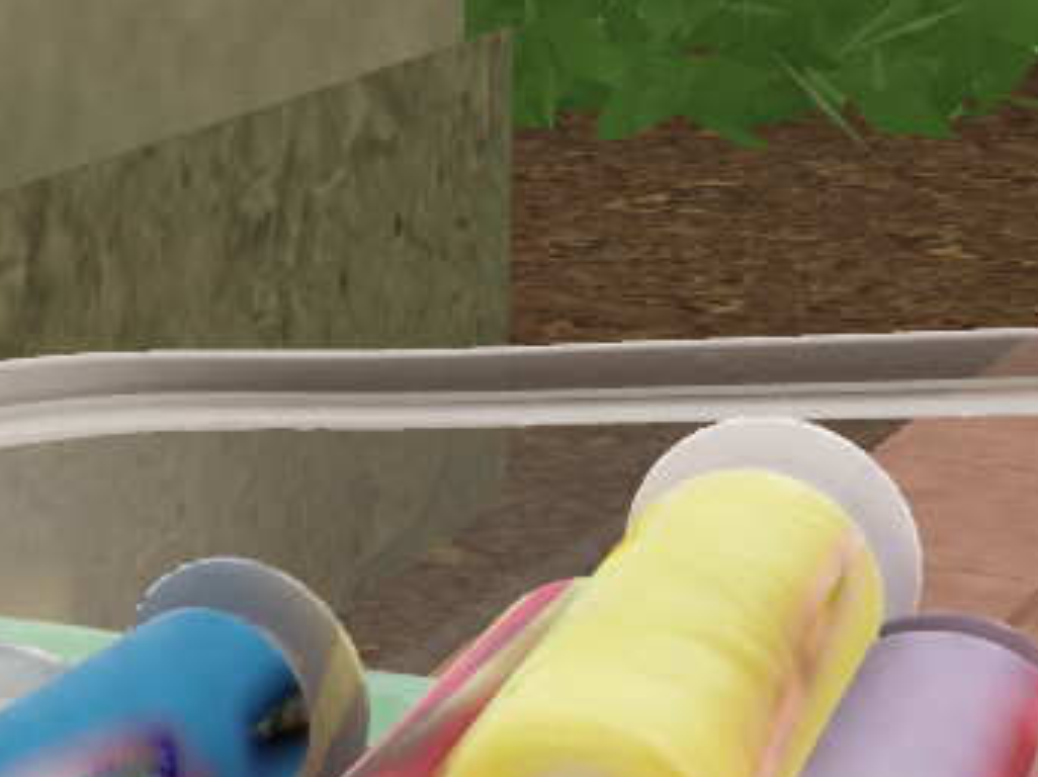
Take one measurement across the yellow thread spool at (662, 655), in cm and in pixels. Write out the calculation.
Physical size: about 1.9 cm
Edges: (577, 595), (806, 758)
Size in the image = sqrt((806 - 577)^2 + (758 - 595)^2) = 281 px
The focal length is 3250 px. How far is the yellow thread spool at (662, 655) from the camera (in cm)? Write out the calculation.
Distance = focal length * physical size / size in the image = 3250 * 1.9 / 281 = 22.0 cm
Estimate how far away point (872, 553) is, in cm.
23.6
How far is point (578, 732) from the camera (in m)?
0.195
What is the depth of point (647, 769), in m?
0.195
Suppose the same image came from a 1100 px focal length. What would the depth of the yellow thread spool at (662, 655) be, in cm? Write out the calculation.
Distance = focal length * physical size / size in the image = 1100 * 1.9 / 281 = 7.4 cm
